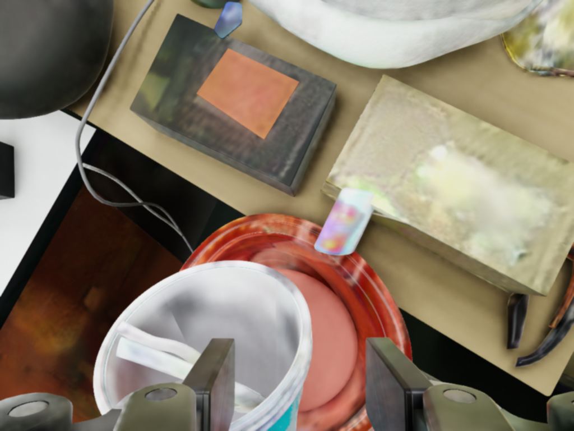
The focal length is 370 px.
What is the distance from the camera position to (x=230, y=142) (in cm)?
26.0

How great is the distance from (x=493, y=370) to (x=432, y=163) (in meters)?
0.95

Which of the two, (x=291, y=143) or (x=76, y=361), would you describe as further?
(x=76, y=361)

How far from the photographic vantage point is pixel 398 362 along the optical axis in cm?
8.6

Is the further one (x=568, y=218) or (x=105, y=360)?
(x=568, y=218)

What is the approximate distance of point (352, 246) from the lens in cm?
25.1

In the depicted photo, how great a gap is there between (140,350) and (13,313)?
1.23 metres

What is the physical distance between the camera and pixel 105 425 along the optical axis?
0.212 ft

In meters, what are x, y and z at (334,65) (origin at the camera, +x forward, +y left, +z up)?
(0.309, -0.040, 0.126)

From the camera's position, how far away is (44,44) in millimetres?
262

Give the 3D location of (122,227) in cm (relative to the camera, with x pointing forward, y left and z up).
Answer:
(108.9, 48.7, -3.4)

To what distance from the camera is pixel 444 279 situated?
281 millimetres

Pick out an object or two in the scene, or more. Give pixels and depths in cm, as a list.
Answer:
- black box (248,125): 26.0 cm
- small carton (482,229): 24.2 cm

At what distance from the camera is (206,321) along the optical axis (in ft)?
0.71

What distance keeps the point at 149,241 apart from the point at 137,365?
37.53 inches

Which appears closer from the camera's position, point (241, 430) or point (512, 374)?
point (241, 430)

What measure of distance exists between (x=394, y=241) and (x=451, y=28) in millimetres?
151

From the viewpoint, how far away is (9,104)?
276mm
